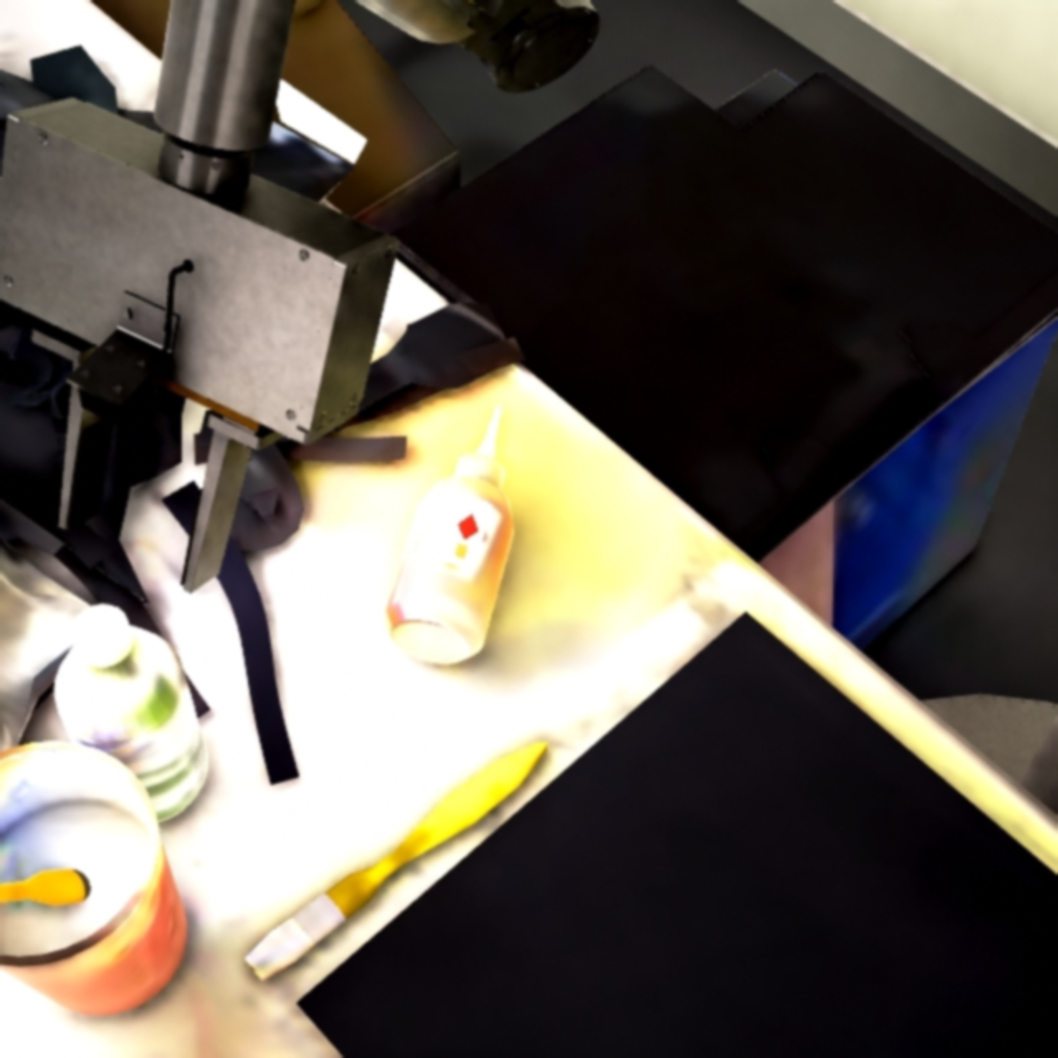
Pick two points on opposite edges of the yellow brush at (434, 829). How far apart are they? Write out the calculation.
Physical size ≈ 21.0 cm
Edges: (253, 969), (547, 743)
Apparent size = √((547 - 253)² + (969 - 743)²) = 371 px
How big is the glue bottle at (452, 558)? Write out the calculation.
Physical size ≈ 11.6 cm
Edges: (424, 660), (476, 477)
Apparent size = √((476 - 424)² + (660 - 477)²) = 190 px
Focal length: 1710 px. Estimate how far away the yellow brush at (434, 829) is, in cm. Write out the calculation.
Distance from the camera = focal length × physical size / apparent size = 1710 × 21.0 / 371 = 96.8 cm
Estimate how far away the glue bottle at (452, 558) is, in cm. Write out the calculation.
Distance from the camera = focal length × physical size / apparent size = 1710 × 11.6 / 190 = 104.4 cm
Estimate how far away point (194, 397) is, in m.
0.723
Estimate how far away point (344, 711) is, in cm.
102.2
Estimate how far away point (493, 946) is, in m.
0.940
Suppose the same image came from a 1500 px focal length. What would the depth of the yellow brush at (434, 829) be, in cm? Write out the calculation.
Distance from the camera = focal length × physical size / apparent size = 1500 × 21.0 / 371 = 84.9 cm
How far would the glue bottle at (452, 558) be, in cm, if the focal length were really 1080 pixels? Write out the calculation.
Distance from the camera = focal length × physical size / apparent size = 1080 × 11.6 / 190 = 65.9 cm
